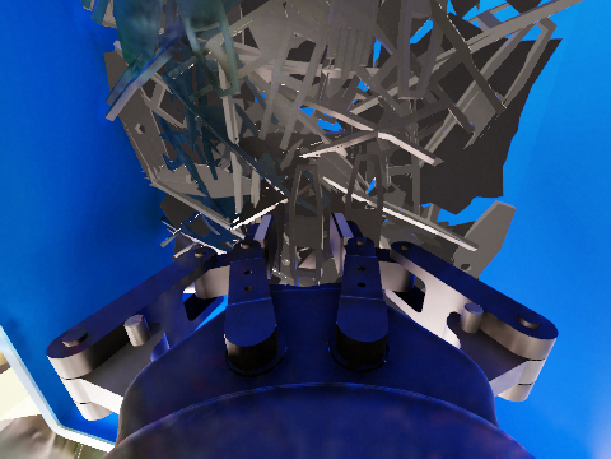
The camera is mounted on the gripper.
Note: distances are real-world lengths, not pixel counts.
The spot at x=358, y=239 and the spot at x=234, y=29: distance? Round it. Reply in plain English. I get 13 cm.
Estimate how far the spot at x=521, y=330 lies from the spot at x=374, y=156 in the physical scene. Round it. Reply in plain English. 10 cm or so.
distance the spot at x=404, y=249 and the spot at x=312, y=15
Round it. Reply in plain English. Straight line: 12 cm.
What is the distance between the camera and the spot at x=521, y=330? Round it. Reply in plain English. 7 cm.
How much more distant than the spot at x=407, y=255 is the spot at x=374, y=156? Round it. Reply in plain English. The spot at x=374, y=156 is farther by 4 cm.
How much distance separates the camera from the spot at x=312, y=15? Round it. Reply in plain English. It's roughly 13 cm from the lens.
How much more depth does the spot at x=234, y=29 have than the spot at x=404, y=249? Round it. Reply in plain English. Something like 3 cm.
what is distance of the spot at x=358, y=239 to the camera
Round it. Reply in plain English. Looks like 12 cm.
